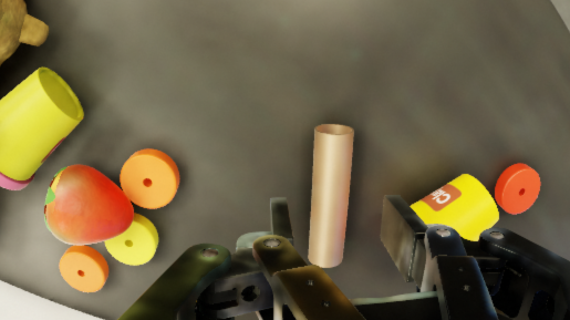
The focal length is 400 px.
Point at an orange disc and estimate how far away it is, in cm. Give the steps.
Position in the image: (145, 174)
Endpoints: (123, 165), (175, 191)
Span in the image = sqrt((175 - 123)^2 + (191 - 165)^2) = 58 px
True span: about 3.3 cm
Depth = focal length * true span / span in the image = 400 * 3.3 / 58 = 22.8 cm
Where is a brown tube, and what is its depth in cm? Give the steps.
Position in the image: (328, 236)
Endpoints: (327, 267), (334, 124)
Span in the image = sqrt((334 - 327)^2 + (267 - 124)^2) = 143 px
True span: about 8.4 cm
Depth = focal length * true span / span in the image = 400 * 8.4 / 143 = 23.5 cm
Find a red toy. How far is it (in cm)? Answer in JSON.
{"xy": [76, 197], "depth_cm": 19.1}
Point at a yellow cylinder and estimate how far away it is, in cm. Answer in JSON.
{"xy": [37, 121], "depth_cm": 18.0}
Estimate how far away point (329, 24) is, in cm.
20.8
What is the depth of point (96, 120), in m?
0.220
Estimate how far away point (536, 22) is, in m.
0.209
